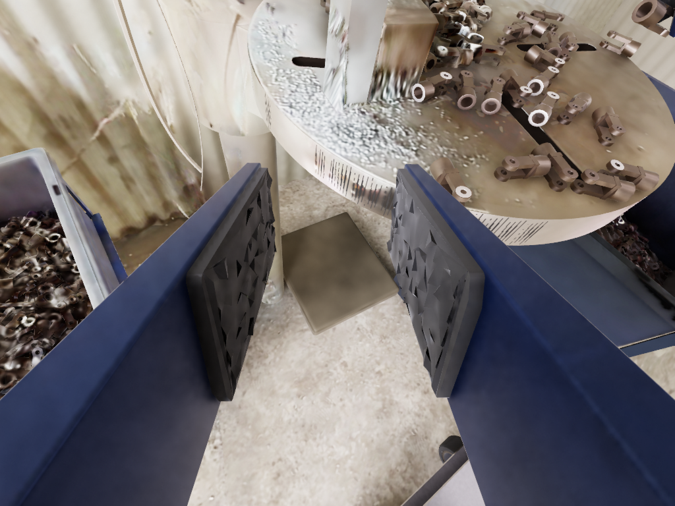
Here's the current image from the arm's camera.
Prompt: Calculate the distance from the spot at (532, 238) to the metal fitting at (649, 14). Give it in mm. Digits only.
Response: 153

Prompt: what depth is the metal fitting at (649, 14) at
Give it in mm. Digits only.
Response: 199

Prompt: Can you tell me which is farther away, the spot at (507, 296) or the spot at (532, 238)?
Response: spot at (532, 238)

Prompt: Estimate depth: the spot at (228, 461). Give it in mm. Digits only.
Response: 819

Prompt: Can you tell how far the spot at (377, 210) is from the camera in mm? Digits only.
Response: 219

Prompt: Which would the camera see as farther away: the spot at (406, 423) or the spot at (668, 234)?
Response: spot at (406, 423)

